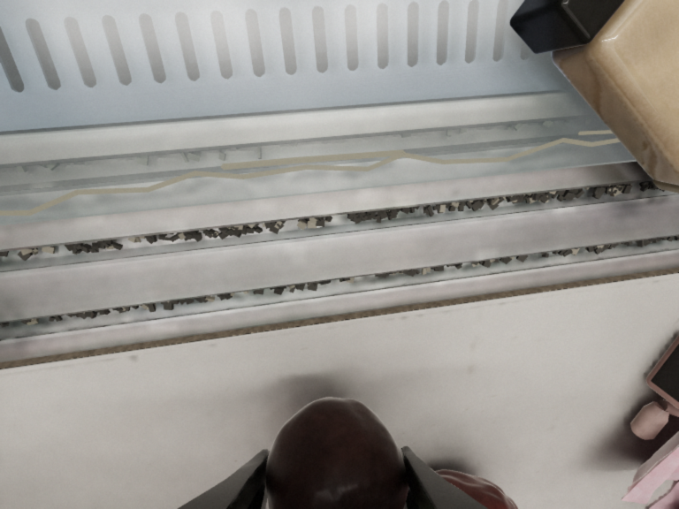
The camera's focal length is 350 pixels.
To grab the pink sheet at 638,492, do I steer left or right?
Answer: right
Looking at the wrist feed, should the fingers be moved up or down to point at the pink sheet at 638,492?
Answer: Down in the wrist-cam view.
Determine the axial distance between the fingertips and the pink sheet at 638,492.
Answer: It's 1.7 inches.
